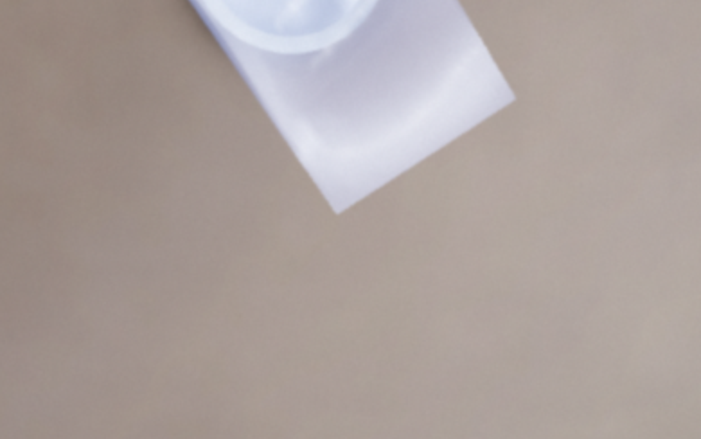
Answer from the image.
How far is the surface at <243, 96> from where the picture was taken?
roughly 16.9 centimetres

How far away does the surface at <8, 62> sit from the point where this was shot?
roughly 16.7 centimetres

From the camera, how far is the surface at <426, 232>?
roughly 17.3 centimetres

Tell me how far into the scene the surface at <615, 29> sits, measured from the camera.
roughly 16.8 centimetres

The surface at <90, 420> — depth?
roughly 17.7 centimetres

Let me know the depth of the surface at <248, 274>.
roughly 17.4 centimetres

Can you tell how far the surface at <230, 126> is from the camera?
roughly 17.0 centimetres

